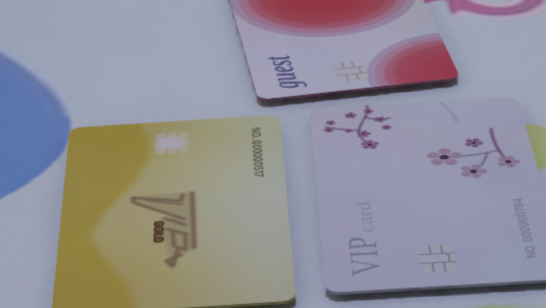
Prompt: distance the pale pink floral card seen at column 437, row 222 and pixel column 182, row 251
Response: As the crow flies, the pale pink floral card seen at column 437, row 222 to pixel column 182, row 251 is 6.0 centimeters.

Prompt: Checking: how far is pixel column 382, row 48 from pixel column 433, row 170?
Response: Between pixel column 382, row 48 and pixel column 433, row 170, the distance is 6.8 centimeters.

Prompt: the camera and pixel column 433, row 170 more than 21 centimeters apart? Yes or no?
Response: Yes

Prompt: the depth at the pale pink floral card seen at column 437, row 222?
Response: The pale pink floral card seen at column 437, row 222 is at a depth of 46.8 centimeters.

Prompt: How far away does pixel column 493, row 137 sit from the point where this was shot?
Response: The z-distance from the camera to pixel column 493, row 137 is 50.2 centimeters.

